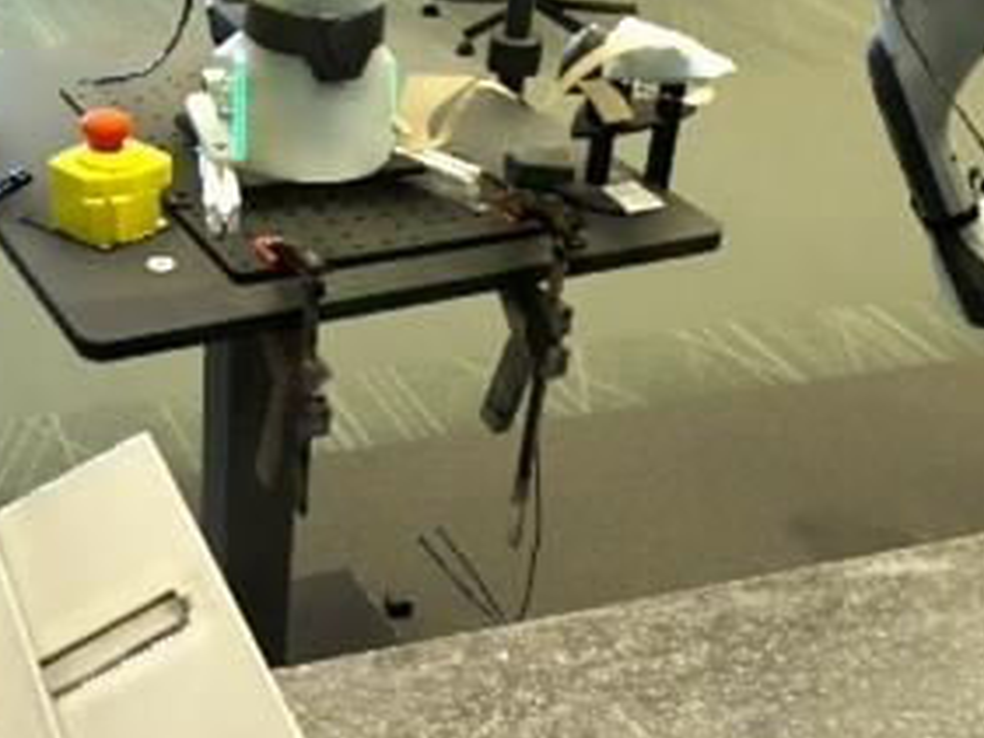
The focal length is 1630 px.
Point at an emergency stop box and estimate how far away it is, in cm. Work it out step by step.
Pixel: (110, 194)
Opposite edges: (54, 157), (171, 227)
Apparent size = sqrt((171 - 54)^2 + (227 - 157)^2) = 136 px
True size ≈ 11.5 cm
Distance = focal length * true size / apparent size = 1630 * 11.5 / 136 = 137.8 cm
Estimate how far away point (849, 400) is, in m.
2.862
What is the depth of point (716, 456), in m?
2.678
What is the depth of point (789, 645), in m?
0.852
